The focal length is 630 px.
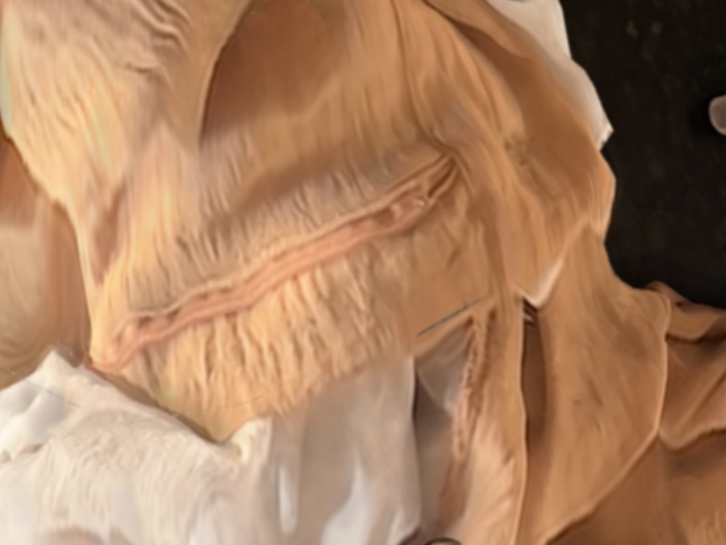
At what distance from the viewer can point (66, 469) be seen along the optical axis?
0.122m

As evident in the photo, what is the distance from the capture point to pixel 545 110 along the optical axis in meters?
0.169

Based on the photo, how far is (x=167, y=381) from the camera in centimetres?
14.4

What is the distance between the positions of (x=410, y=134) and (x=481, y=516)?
94mm

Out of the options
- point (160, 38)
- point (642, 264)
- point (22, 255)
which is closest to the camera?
point (160, 38)

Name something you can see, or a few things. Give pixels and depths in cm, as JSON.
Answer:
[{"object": "beige fabric garment", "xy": [260, 168], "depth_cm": 14.3}]

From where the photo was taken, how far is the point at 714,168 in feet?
0.696

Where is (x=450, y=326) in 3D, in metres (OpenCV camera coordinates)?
(0.021, 0.012, 0.146)

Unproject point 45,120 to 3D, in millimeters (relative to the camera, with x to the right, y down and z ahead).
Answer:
(-75, -39, 136)

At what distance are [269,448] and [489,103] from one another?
102mm

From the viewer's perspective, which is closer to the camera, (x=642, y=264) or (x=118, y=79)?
(x=118, y=79)

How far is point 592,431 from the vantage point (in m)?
0.157

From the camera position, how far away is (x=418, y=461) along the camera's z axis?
14.5 centimetres

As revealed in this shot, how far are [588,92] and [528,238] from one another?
5.2cm

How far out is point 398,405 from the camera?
0.142 meters

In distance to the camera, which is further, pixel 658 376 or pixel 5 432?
pixel 658 376

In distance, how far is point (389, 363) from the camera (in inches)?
5.49

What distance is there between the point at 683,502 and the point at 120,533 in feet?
0.552
